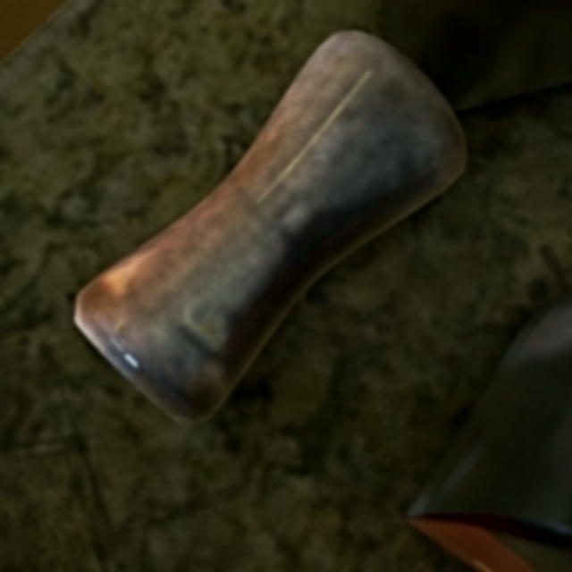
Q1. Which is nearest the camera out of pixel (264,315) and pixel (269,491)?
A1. Pixel (264,315).

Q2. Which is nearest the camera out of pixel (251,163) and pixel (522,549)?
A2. Pixel (522,549).

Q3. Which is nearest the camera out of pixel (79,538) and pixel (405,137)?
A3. Pixel (405,137).

